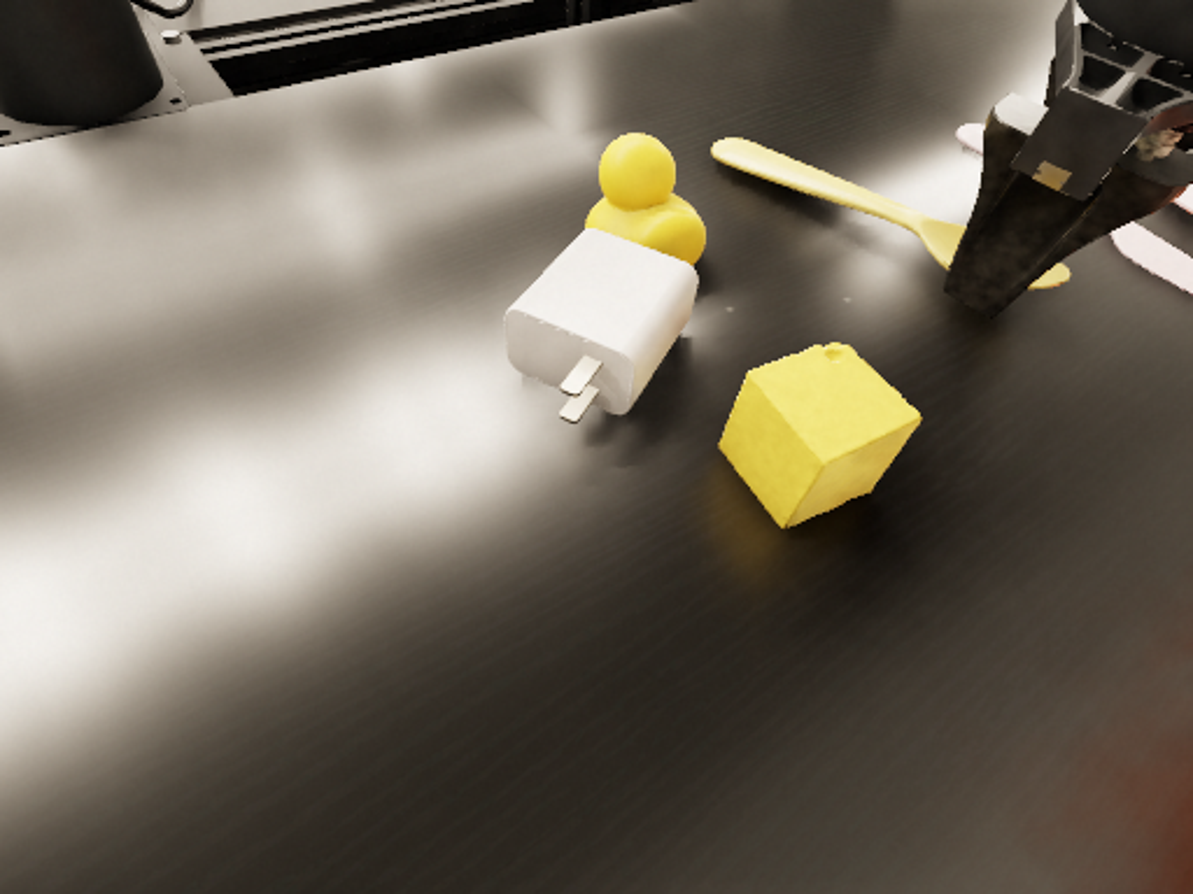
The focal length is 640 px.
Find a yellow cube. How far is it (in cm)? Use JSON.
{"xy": [837, 450], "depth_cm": 16.2}
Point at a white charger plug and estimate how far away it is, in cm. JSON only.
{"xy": [609, 348], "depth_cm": 18.7}
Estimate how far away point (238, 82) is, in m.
0.453
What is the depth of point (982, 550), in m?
0.188
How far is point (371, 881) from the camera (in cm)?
13.1
